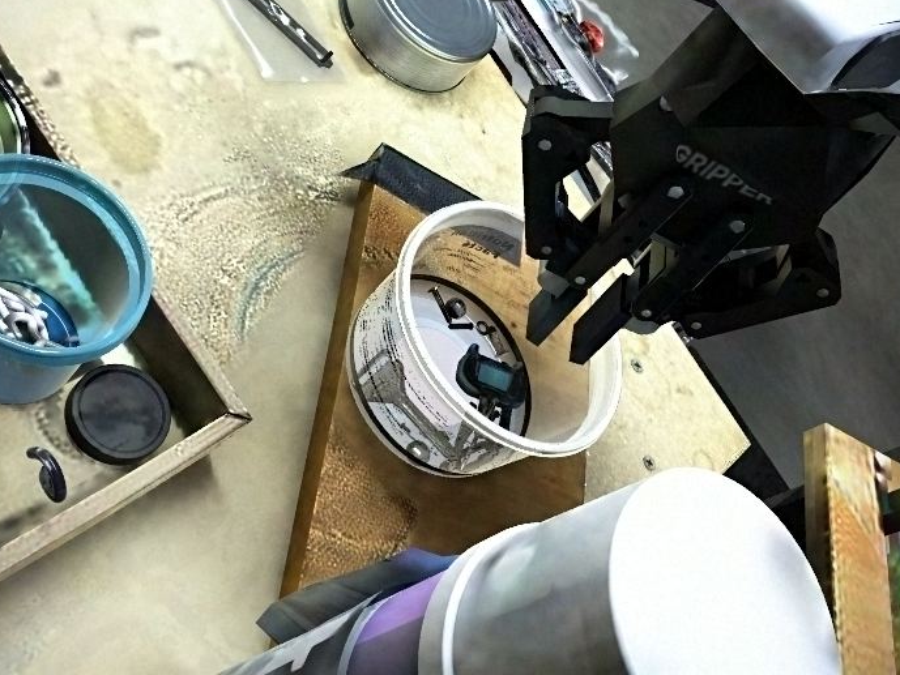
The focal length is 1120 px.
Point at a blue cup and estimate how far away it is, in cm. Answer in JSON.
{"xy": [71, 221], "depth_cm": 40.7}
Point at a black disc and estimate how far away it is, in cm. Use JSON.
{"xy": [131, 402], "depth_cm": 42.6}
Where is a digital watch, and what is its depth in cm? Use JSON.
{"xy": [485, 372], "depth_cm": 51.9}
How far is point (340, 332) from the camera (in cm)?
50.6
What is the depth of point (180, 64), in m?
0.535
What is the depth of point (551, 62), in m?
0.982
